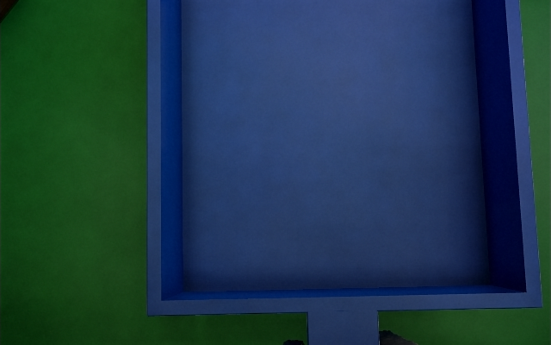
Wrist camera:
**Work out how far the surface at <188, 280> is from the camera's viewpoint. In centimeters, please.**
Estimated at 14.5 cm.

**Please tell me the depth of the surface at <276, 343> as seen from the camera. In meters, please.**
Around 0.179 m.

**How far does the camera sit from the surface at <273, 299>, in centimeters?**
Its depth is about 12.1 cm.

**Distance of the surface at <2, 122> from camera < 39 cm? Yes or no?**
Yes

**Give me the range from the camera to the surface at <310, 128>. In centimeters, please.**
Around 14.8 cm.

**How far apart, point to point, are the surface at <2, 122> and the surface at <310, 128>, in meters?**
It's about 0.104 m.

